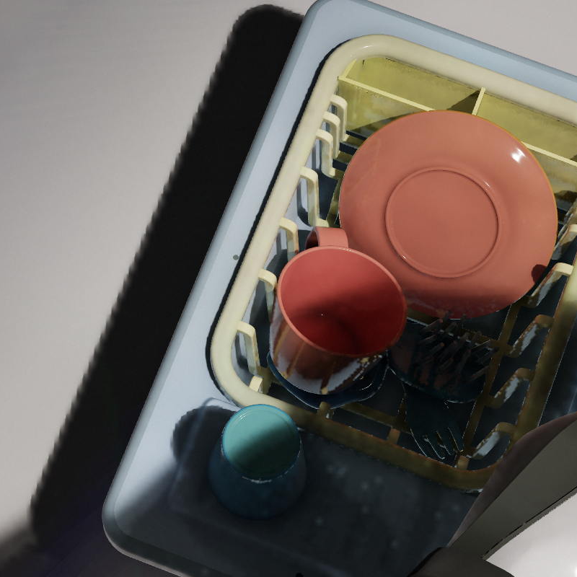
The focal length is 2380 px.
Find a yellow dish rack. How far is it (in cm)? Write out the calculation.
Position in the image: (576, 164)
Opposite edges: (348, 449), (494, 71)
Apparent span = sqrt((494 - 348)^2 + (449 - 71)^2) = 405 px
Real span ≈ 18.1 cm
Distance = focal length * real span / apparent span = 2380 * 18.1 / 405 = 106.4 cm
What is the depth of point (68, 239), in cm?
112.3
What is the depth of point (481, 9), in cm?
115.9
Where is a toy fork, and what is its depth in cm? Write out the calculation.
Position in the image: (423, 410)
Opposite edges: (408, 424), (448, 408)
Apparent span = sqrt((448 - 408)^2 + (424 - 408)^2) = 43 px
Real span ≈ 1.9 cm
Distance = focal length * real span / apparent span = 2380 * 1.9 / 43 = 105.2 cm
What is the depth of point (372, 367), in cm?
102.7
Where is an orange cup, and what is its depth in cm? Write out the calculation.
Position in the image: (339, 312)
Opposite edges: (277, 369), (376, 261)
Apparent span = sqrt((376 - 277)^2 + (369 - 261)^2) = 147 px
Real span ≈ 6.4 cm
Distance = focal length * real span / apparent span = 2380 * 6.4 / 147 = 103.6 cm
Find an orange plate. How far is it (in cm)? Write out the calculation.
Position in the image: (413, 179)
Opposite edges: (373, 132), (529, 290)
Apparent span = sqrt((529 - 373)^2 + (290 - 132)^2) = 222 px
Real span ≈ 9.8 cm
Distance = focal length * real span / apparent span = 2380 * 9.8 / 222 = 105.1 cm
